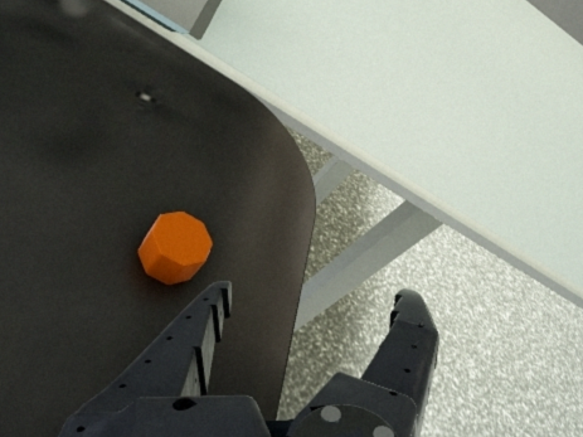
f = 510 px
Operator: Determine if the end effector, advanced 100 mm along its pointing direction, would still be short of the orange octagonal token at column 164, row 249.
A. Yes B. No
Robot: B
Operator: What's the distance between the gripper's fingertips and point column 305, row 189?
A. 109 mm B. 182 mm C. 39 mm D. 65 mm
Robot: B
Operator: Figure out the distance from the fingertips to point column 224, row 0.
A. 217 mm B. 330 mm
Robot: B
